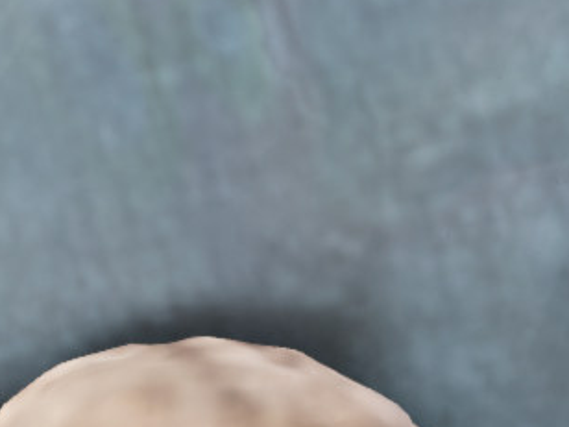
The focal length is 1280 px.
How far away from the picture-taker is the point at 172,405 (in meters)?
0.13

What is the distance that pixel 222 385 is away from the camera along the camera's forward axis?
132 millimetres

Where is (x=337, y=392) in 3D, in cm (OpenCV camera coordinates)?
(0.6, 1.9, 13.6)

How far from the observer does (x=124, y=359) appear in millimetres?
136

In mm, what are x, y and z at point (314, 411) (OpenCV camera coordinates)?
(3, 20, 132)

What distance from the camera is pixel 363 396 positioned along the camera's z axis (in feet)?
0.46

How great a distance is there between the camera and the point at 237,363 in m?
0.14

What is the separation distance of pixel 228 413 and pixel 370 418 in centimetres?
1.6

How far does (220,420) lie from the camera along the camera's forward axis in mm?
127

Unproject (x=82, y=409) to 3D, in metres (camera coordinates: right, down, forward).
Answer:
(-0.021, 0.020, 0.131)

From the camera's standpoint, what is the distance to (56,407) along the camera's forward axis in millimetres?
133

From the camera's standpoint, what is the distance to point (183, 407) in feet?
0.42

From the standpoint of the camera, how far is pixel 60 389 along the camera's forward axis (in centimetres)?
13.5
